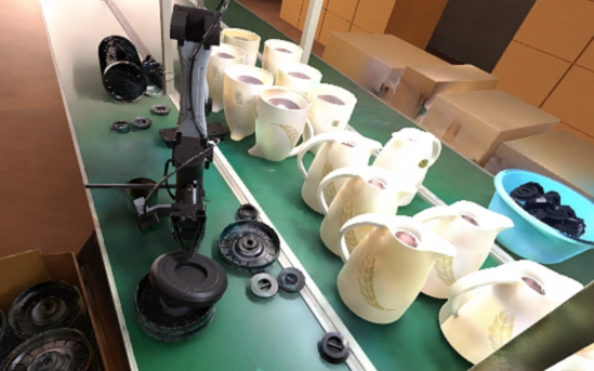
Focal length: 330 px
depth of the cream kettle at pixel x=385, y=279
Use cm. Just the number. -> 59.3
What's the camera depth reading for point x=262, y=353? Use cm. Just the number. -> 55.3
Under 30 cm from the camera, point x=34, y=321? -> no
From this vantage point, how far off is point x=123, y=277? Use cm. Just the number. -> 59.8
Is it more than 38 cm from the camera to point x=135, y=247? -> yes
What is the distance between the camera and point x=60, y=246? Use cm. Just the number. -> 141.0
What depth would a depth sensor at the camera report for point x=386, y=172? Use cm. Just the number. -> 75.0
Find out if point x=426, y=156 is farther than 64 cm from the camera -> yes
